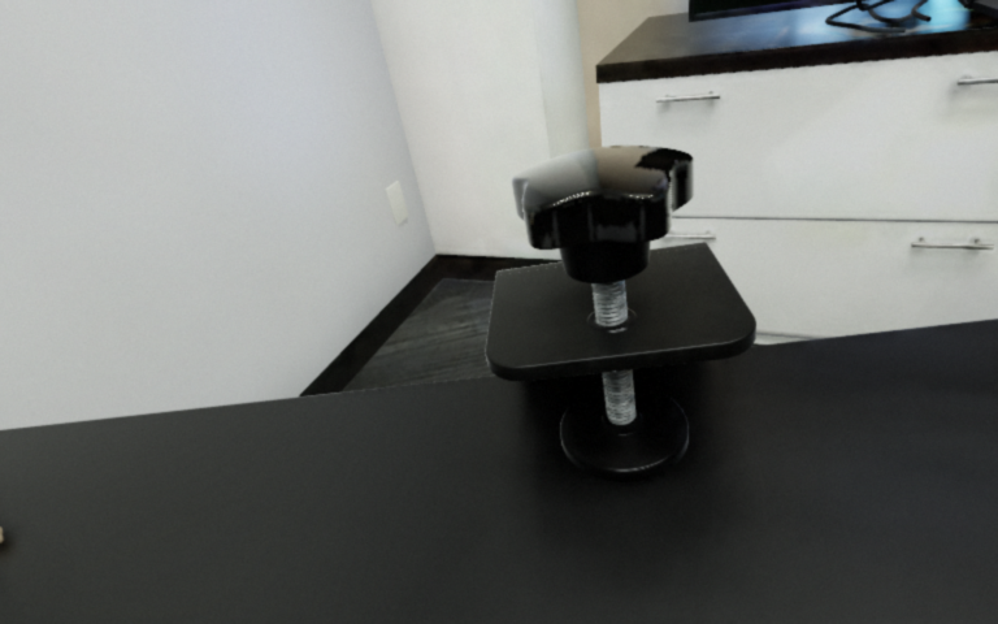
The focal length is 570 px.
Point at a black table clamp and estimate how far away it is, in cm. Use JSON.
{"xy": [630, 196], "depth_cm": 12.6}
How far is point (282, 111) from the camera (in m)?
1.33
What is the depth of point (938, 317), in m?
1.26
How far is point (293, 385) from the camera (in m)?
1.43
